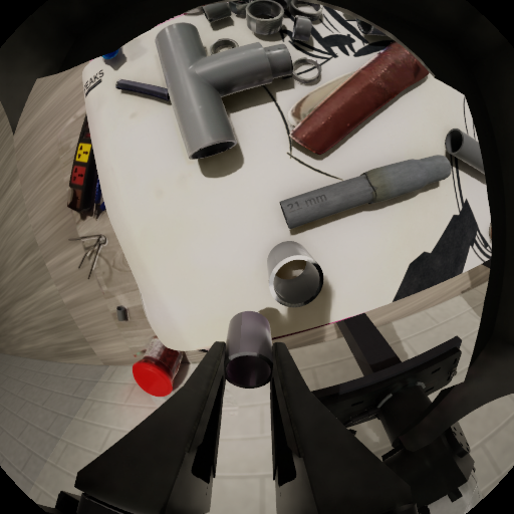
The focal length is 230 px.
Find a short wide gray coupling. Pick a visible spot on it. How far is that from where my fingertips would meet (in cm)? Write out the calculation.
Where the fingertips would meet: pixel (249, 350), depth ≈ 9.8 cm
Short wide gray coupling: pixel (298, 289), depth ≈ 16.0 cm
Ahead = object depth − fingertip depth = 16.0 − 9.8 = 6.2 cm
Right of the fingertips ≈ 3.3 cm
Down from the fingertips ≈ -1.9 cm
Distance = √(ahead² + right² + down²) = √(6.2² + 3.3² + (-1.9)²) = 7.3 cm
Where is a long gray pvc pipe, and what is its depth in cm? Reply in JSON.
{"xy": [309, 208], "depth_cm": 14.5}
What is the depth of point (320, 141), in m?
0.141
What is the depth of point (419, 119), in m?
0.141
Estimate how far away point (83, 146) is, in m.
0.367
